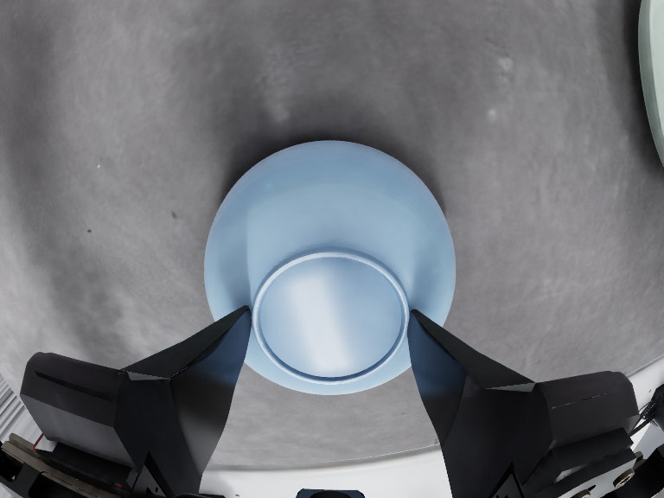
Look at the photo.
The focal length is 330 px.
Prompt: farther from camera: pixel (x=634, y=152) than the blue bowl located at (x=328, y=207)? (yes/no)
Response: Yes

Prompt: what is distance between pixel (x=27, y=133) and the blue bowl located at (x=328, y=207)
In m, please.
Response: 0.230 metres

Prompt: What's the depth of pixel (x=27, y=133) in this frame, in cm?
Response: 15.1 centimetres

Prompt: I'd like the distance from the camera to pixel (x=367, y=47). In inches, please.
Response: 5.6 inches

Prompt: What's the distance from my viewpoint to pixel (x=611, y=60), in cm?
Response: 13.1 centimetres

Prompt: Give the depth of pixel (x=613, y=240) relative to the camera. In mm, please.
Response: 178 millimetres

